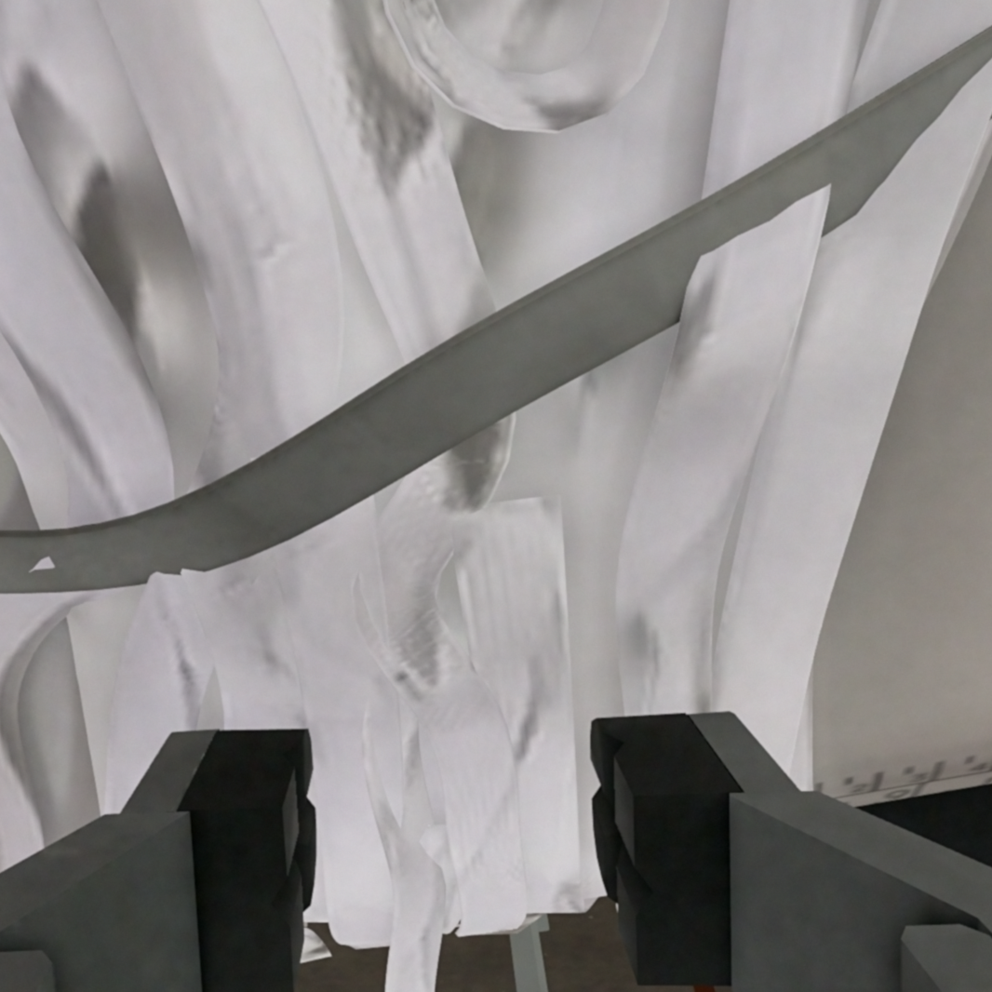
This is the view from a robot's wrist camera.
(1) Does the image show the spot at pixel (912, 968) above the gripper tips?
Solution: no
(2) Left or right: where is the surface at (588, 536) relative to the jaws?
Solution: right
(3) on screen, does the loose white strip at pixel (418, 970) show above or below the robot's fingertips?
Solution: below
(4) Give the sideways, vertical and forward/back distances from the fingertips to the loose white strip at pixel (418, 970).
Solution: left: 0.4 centimetres, down: 5.8 centimetres and forward: 4.1 centimetres
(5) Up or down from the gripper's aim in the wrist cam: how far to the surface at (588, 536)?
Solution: up: 2.6 centimetres
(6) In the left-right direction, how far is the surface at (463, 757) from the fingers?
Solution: right: 0.2 centimetres
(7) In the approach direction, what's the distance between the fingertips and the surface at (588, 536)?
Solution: around 0.5 centimetres
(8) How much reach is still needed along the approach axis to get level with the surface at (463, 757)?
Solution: around 1.3 centimetres
